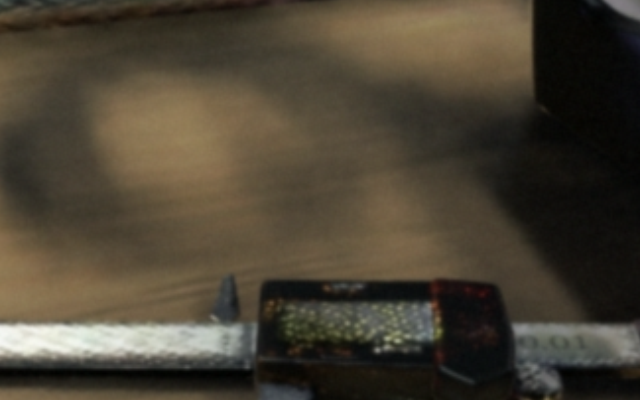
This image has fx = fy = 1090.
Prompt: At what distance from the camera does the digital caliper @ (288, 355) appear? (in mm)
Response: 255

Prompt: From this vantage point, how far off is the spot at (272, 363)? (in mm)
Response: 254

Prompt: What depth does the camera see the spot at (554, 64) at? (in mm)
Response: 364

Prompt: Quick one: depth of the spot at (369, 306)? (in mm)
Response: 270

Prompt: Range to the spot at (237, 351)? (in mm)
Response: 266

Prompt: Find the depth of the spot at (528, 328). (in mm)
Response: 276

